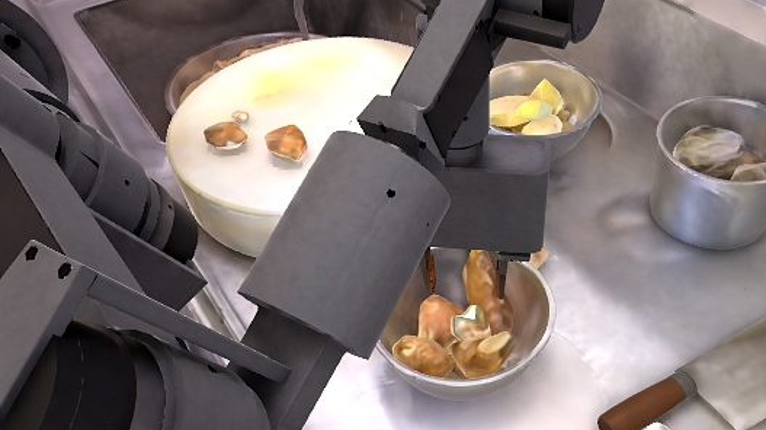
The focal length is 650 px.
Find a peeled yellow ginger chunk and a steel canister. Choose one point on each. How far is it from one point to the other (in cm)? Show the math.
Peeled yellow ginger chunk: pixel (547, 99), depth ≈ 84.7 cm
Steel canister: pixel (746, 214), depth ≈ 70.4 cm
Difference in the image plane ≈ 25.8 cm
Depth difference = 84.7 - 70.4 = 14.3 cm
Straight-line distance = √(difference in the image plane² + depth difference²) = √(25.8² + 14.3²) = 29.5 cm
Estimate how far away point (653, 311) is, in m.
0.70
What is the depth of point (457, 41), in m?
0.34
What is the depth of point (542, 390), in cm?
63.6
